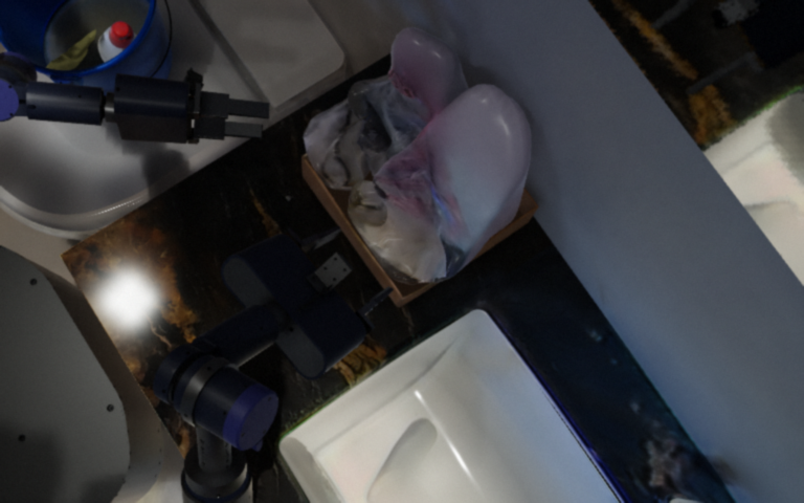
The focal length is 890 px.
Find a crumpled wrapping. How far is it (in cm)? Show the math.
Position in the image: (348, 168)
Endpoints: (322, 112), (360, 181)
Span in the image = sqrt((360 - 322)^2 + (181 - 112)^2) = 79 px
Real span: about 10.5 cm
Depth = focal length * real span / span in the image = 890 * 10.5 / 79 = 118.3 cm
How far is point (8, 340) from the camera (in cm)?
162.5
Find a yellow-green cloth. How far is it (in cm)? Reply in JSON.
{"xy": [61, 64], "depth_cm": 152.9}
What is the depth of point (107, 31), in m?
1.435
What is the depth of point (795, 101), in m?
0.588
